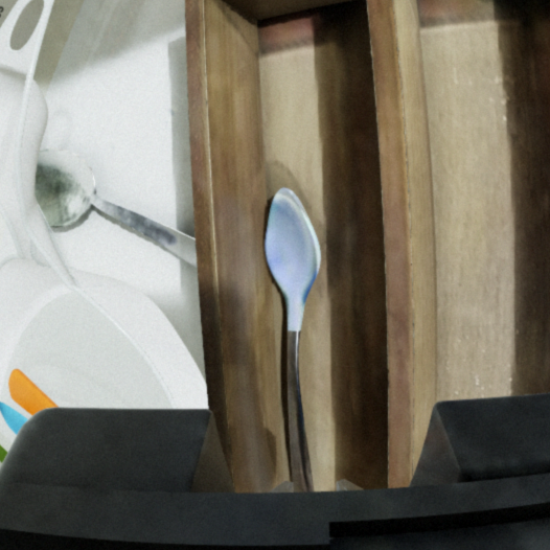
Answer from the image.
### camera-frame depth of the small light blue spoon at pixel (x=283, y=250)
22.5 centimeters.

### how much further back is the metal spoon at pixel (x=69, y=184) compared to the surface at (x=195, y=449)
23.8 centimeters.

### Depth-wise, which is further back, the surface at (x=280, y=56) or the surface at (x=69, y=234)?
The surface at (x=69, y=234).

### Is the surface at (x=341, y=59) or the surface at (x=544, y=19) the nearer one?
The surface at (x=544, y=19).

